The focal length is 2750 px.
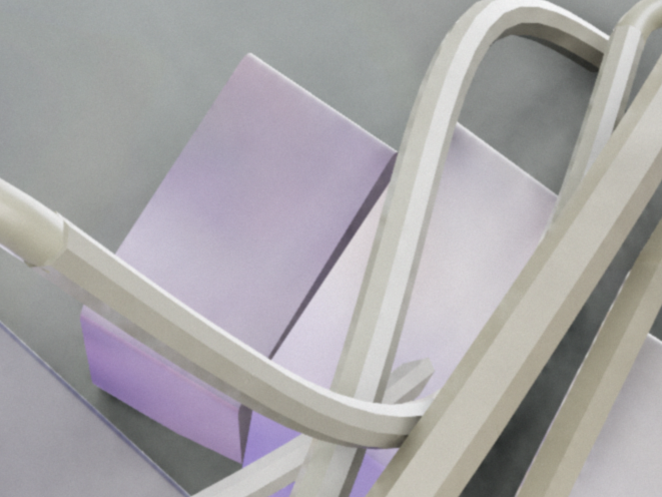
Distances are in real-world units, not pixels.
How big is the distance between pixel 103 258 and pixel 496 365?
0.265ft

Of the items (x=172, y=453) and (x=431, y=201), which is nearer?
(x=431, y=201)

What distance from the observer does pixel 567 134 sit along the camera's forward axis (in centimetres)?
41.0

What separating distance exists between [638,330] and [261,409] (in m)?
0.08

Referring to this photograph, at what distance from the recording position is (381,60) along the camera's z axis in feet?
1.37

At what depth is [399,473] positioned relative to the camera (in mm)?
284

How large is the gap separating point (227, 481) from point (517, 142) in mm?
94

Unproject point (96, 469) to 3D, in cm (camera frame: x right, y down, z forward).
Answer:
(-3.2, 3.0, 37.7)

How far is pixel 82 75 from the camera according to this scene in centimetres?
41.7

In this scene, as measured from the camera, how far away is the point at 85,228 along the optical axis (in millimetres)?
406

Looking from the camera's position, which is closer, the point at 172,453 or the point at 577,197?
the point at 577,197

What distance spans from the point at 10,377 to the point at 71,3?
0.07m

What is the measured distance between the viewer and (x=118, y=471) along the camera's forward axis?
37.7 cm

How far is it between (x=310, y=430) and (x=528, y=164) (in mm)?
144

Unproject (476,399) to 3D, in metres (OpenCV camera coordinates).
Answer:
(0.015, 0.016, 0.293)

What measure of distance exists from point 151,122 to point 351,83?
0.03m

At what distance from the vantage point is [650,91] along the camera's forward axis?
13.40 inches

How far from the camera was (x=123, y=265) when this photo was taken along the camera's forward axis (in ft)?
0.75

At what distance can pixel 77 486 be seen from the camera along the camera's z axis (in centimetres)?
37.6

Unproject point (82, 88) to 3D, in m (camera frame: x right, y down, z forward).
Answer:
(-0.038, -0.024, 0.416)
